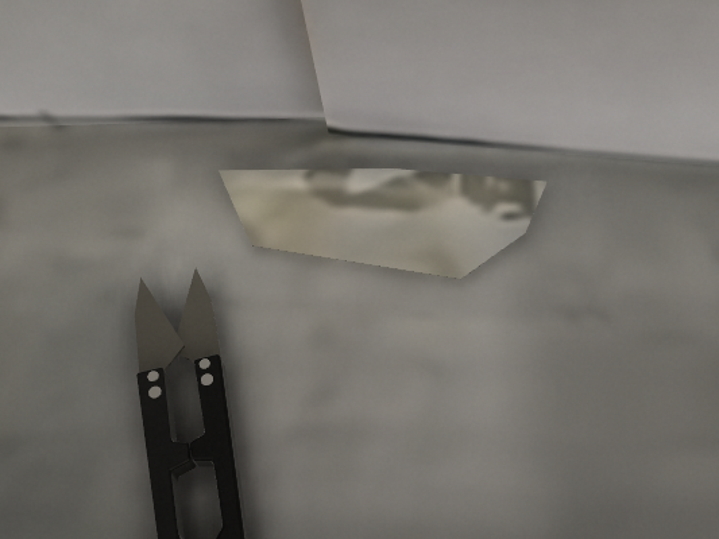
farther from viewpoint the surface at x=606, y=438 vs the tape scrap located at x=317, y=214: the tape scrap located at x=317, y=214
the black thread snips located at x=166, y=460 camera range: 215 mm
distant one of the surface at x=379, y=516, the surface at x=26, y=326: the surface at x=26, y=326
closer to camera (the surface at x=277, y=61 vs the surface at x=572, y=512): the surface at x=572, y=512
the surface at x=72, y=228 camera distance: 270 mm
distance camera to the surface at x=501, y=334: 240 mm
